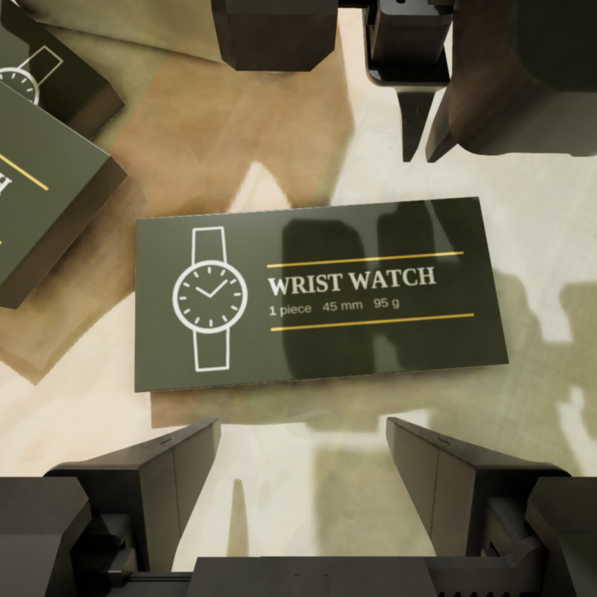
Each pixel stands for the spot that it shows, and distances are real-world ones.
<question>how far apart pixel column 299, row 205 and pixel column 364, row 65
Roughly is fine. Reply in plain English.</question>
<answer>Close to 4 inches.</answer>
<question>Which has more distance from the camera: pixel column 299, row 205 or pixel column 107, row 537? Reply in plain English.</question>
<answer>That's pixel column 299, row 205.</answer>
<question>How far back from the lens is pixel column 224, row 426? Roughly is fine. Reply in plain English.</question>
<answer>Looks like 8 inches.</answer>
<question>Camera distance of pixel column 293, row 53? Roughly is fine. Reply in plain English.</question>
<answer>5 inches, roughly.</answer>
